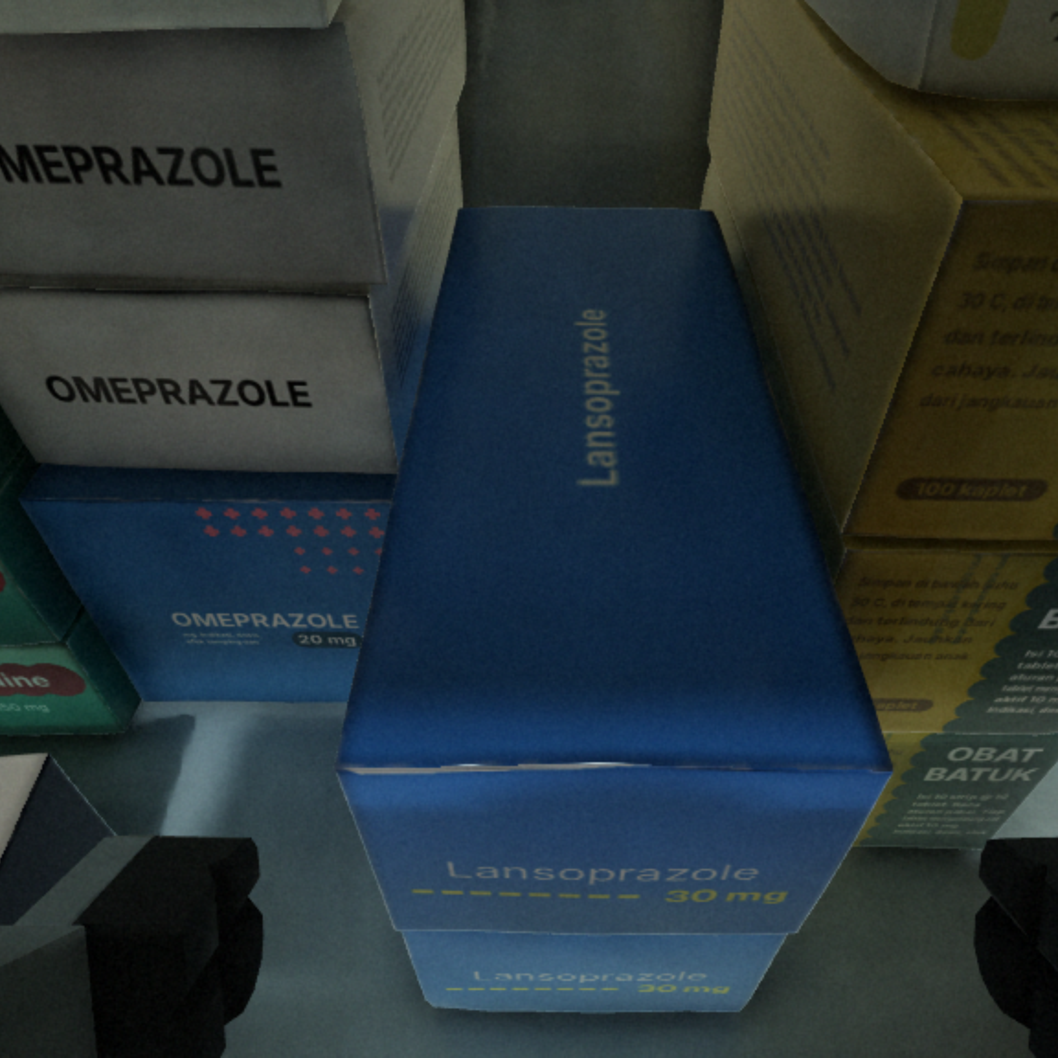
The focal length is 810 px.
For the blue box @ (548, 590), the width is 7 cm.
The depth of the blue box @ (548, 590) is 13 cm.
